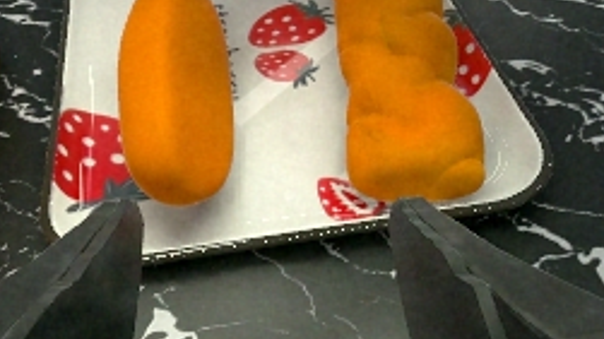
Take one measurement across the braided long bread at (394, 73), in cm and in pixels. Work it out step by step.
True span ~ 6.6 cm
Endpoints: (344, 78), (456, 68)
Span in the image = sqrt((456 - 344)**2 + (78 - 68)**2) = 112 px
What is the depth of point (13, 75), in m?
0.466
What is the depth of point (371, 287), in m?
0.332
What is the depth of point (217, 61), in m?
0.415
